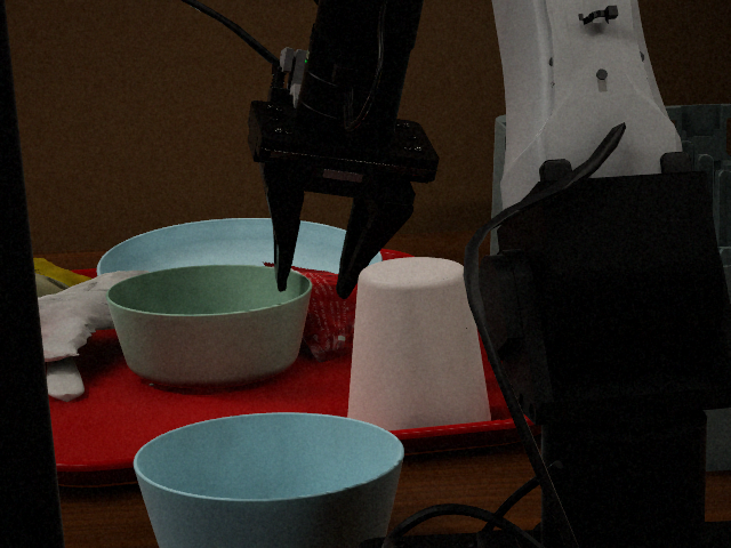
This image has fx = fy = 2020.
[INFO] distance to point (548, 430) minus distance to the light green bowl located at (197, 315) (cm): -35.2
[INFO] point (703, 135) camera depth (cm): 146.0
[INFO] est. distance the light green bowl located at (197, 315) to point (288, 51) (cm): 19.1
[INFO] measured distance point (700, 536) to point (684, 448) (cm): 4.1
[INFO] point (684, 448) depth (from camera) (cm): 74.5
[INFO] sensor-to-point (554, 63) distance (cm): 76.7
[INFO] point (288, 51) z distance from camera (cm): 121.0
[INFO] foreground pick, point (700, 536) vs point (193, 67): point (700, 536)
